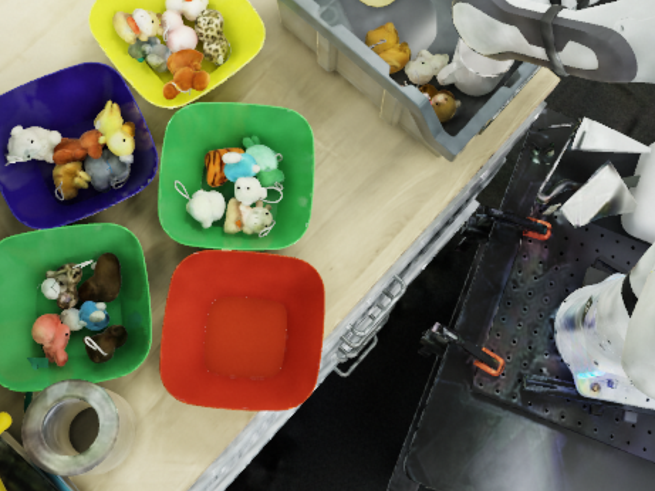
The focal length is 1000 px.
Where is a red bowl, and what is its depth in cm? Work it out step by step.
Position in the image: (237, 322)
Endpoints: (163, 323), (323, 339)
Size in pixels = √((323 - 163)² + (339 - 323)²) = 161 px
Actual size ≈ 19.9 cm
Distance from the camera = focal length × actual size / size in pixels = 1000 × 19.9 / 161 = 123.6 cm
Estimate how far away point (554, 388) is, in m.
1.430
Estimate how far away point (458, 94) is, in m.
1.434
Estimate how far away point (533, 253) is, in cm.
150.1
